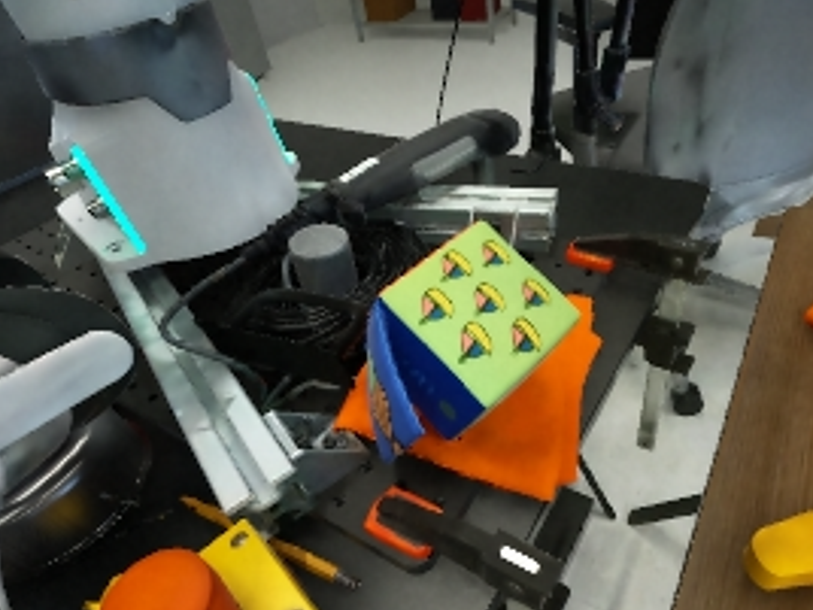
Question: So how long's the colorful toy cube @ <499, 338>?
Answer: 113mm

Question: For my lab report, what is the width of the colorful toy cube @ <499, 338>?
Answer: 76mm

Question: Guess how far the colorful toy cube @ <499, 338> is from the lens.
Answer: 246mm

